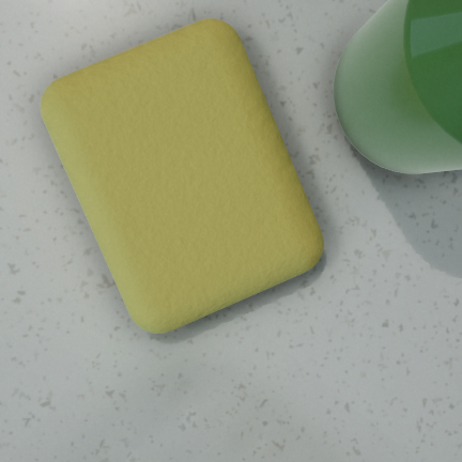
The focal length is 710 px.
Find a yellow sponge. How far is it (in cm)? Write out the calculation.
Location: (198, 185)
Endpoints: (128, 49), (237, 302)
Apparent span = sqrt((237 - 128)^2 + (302 - 49)^2) = 275 px
True span: about 10.7 cm
Distance = focal length * true span / apparent span = 710 * 10.7 / 275 = 27.6 cm
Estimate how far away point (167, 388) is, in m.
0.306
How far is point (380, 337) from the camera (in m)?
0.312
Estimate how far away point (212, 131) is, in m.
0.275
